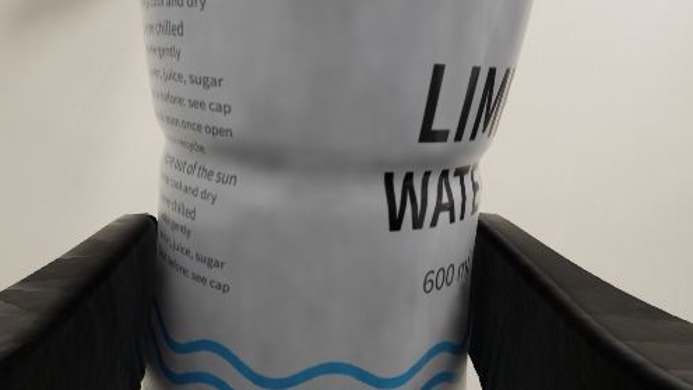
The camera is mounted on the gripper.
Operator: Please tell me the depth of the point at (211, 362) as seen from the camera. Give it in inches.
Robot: 3.5
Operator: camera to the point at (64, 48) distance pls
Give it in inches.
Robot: 12.1
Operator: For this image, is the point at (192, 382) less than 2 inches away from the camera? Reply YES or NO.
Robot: NO.
